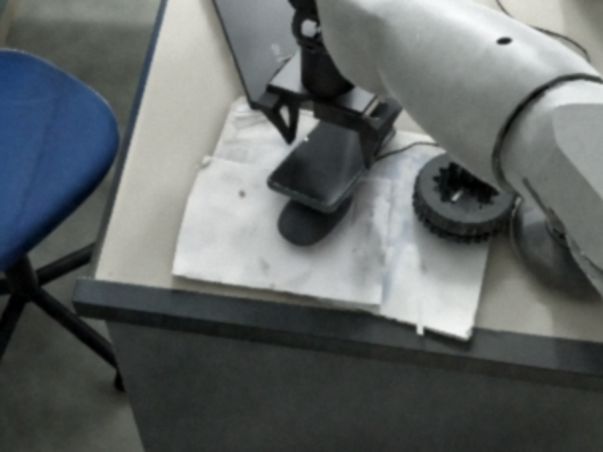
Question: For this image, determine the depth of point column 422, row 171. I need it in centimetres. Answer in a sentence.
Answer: The camera is separated from point column 422, row 171 by 105.4 centimetres.

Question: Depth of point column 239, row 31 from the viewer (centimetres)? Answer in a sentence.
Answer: Looking through the camera, point column 239, row 31 is about 119.7 centimetres away.

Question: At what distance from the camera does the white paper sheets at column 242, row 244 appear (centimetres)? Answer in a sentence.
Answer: The distance between the lens and the white paper sheets at column 242, row 244 is 104.0 centimetres.

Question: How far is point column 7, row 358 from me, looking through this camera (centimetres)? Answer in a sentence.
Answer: The camera is separated from point column 7, row 358 by 177.0 centimetres.

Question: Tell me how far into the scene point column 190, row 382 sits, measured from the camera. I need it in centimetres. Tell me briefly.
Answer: The depth at point column 190, row 382 is 113.4 centimetres.

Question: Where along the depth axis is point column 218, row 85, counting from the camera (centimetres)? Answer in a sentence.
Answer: The camera's distance to point column 218, row 85 comes out to 117.6 centimetres.

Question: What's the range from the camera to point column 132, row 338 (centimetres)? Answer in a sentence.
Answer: The camera is separated from point column 132, row 338 by 105.9 centimetres.

